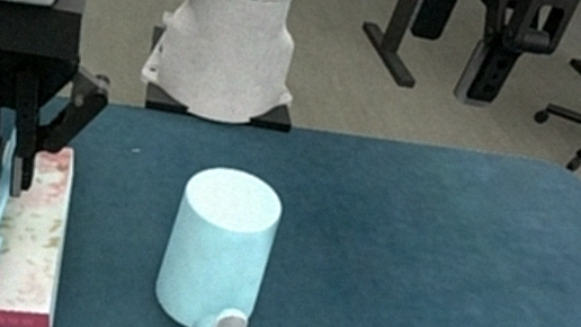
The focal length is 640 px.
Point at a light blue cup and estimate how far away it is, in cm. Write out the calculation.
Position in the image: (226, 252)
Edges: (166, 249), (262, 278)
Size in pixels = sqrt((262 - 166)^2 + (278 - 249)^2) = 100 px
True size ≈ 7.4 cm
Distance = focal length * true size / size in pixels = 640 * 7.4 / 100 = 47.4 cm
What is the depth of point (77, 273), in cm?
50.6
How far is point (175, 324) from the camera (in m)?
0.486
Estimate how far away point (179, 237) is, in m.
0.459
